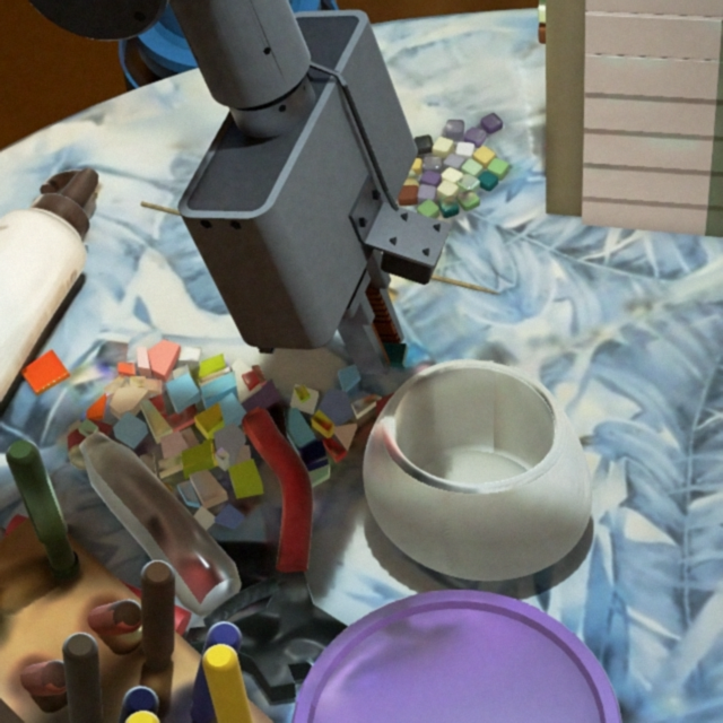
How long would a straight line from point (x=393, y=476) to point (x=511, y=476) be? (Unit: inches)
4 inches
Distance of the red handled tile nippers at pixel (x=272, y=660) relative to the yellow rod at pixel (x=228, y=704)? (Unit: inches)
6 inches
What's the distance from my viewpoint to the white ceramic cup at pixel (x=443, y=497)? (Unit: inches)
37 inches
